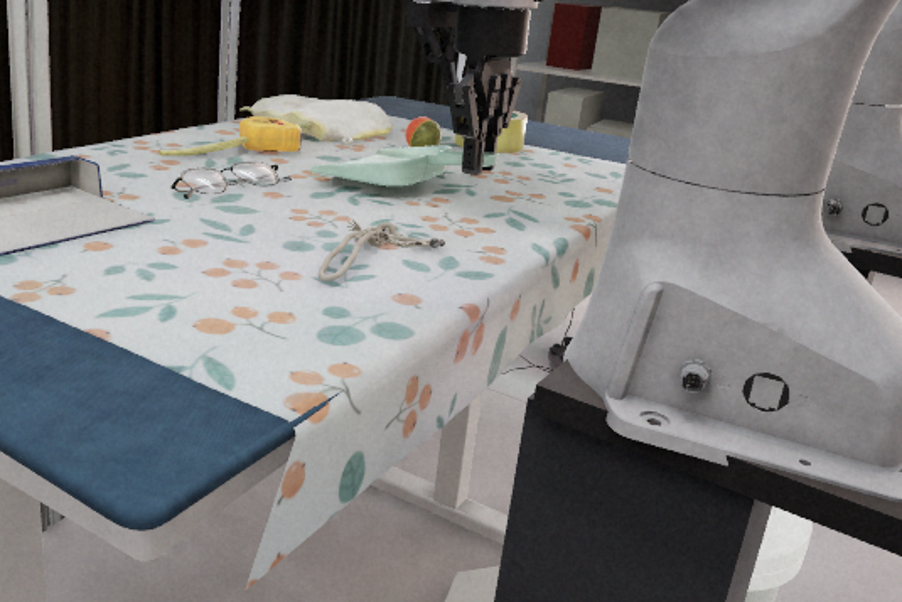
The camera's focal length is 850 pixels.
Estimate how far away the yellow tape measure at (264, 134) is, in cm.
109.7
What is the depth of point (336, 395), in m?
0.528
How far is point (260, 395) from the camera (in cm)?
51.7
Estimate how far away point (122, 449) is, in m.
0.454
